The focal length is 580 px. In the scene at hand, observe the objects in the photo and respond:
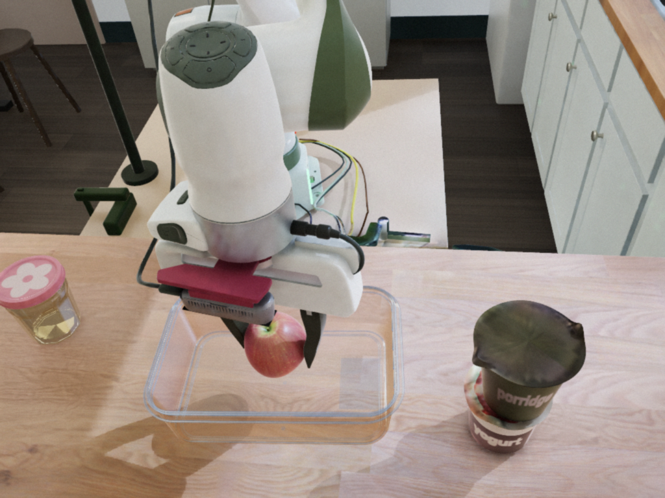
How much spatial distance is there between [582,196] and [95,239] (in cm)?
133.7

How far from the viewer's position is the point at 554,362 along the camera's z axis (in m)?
0.517

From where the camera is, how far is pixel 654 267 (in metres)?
0.805

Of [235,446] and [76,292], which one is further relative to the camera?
[76,292]

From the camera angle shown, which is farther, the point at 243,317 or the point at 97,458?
the point at 97,458

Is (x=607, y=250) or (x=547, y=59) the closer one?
(x=607, y=250)

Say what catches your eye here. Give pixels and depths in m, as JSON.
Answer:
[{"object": "glass jar", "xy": [58, 327], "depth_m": 0.758}, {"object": "yogurt cup", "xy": [495, 430], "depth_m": 0.588}, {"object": "green cup", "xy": [520, 354], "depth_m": 0.525}]

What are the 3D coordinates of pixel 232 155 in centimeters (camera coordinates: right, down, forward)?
(-7.3, -6.8, 42.5)

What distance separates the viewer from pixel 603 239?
1.499 m

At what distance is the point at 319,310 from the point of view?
553mm

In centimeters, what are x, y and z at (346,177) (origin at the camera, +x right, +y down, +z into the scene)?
(2.9, -15.1, 122.4)

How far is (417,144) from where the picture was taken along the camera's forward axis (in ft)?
4.221

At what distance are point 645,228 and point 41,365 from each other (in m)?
1.177

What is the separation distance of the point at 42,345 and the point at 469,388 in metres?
0.555

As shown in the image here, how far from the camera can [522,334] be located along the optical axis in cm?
54.0

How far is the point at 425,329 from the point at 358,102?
0.350m

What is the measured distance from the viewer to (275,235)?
1.613 ft

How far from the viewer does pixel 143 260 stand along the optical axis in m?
0.578
